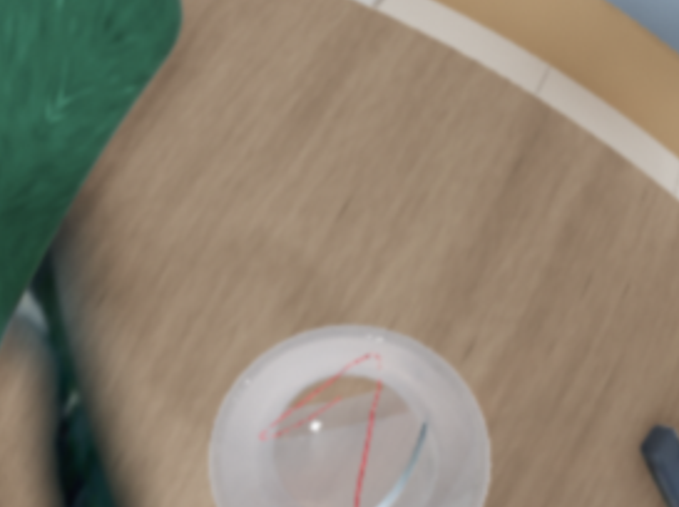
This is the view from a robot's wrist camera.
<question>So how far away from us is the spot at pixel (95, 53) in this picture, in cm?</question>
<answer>20.7</answer>
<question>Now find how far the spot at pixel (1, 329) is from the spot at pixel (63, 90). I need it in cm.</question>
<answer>14.0</answer>
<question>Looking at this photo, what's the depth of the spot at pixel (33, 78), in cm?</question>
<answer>17.7</answer>
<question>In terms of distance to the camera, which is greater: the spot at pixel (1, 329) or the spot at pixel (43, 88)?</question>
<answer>spot at pixel (1, 329)</answer>
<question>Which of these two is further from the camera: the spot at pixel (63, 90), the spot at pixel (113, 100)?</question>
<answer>spot at pixel (113, 100)</answer>
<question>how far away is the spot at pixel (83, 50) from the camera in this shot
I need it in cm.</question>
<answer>19.8</answer>
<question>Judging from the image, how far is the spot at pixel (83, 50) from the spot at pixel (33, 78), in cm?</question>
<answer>3.1</answer>
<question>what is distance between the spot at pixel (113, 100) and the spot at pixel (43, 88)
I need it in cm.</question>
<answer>5.7</answer>
